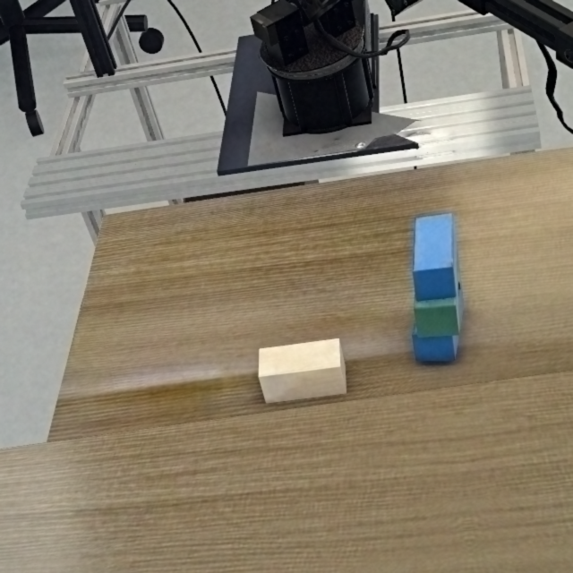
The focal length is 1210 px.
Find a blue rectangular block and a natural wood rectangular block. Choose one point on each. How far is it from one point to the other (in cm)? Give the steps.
Blue rectangular block: pixel (426, 251), depth: about 85.5 cm
Natural wood rectangular block: pixel (293, 363), depth: about 88.5 cm
Difference across the image: about 12.5 cm
Depth difference = 88.5 - 85.5 = 3.0 cm
Total distance = sqrt(difference across the image^2 + depth difference^2) = sqrt(12.5^2 + 3.0^2) = 12.9 cm
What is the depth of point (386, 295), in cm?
96.3
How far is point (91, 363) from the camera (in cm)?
97.6
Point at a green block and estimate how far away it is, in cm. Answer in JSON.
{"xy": [432, 321], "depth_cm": 86.5}
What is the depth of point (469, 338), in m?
0.908
